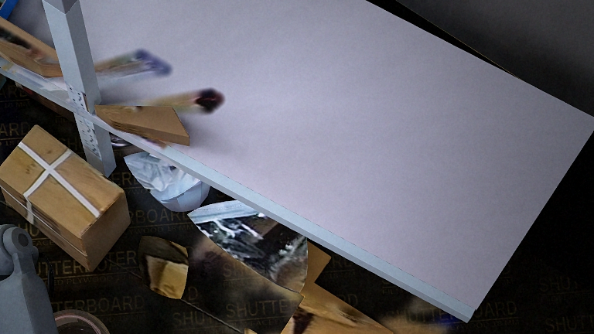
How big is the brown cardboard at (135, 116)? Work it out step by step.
Actual size ≈ 18.2 cm
Opposite edges: (94, 107), (184, 127)
Size in pixels = √((184 - 94)² + (127 - 107)²) = 92 px
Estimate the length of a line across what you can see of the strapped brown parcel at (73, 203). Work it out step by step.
Actual size ≈ 31.0 cm
Opposite edges: (11, 153), (117, 239)
Size in pixels = √((117 - 11)² + (239 - 153)²) = 136 px
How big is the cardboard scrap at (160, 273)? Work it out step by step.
Actual size ≈ 12.0 cm
Opposite edges: (157, 292), (166, 239)
Size in pixels = √((166 - 157)² + (292 - 239)²) = 54 px
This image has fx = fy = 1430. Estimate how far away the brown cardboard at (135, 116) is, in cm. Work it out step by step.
Depth = focal length × actual size / size in pixels = 1430 × 18.2 / 92 = 282.9 cm
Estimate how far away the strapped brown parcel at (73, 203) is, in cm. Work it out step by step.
Depth = focal length × actual size / size in pixels = 1430 × 31.0 / 136 = 326.0 cm
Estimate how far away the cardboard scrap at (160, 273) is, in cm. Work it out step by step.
Depth = focal length × actual size / size in pixels = 1430 × 12.0 / 54 = 317.8 cm
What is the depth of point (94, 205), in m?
3.03
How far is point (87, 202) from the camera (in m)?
3.03
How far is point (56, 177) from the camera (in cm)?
304.5
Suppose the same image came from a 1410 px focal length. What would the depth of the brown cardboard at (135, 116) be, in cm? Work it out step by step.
Depth = focal length × actual size / size in pixels = 1410 × 18.2 / 92 = 278.9 cm
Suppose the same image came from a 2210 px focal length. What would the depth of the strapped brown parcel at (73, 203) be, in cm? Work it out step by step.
Depth = focal length × actual size / size in pixels = 2210 × 31.0 / 136 = 503.8 cm
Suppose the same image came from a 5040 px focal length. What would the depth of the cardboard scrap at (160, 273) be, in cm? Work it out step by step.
Depth = focal length × actual size / size in pixels = 5040 × 12.0 / 54 = 1120.0 cm
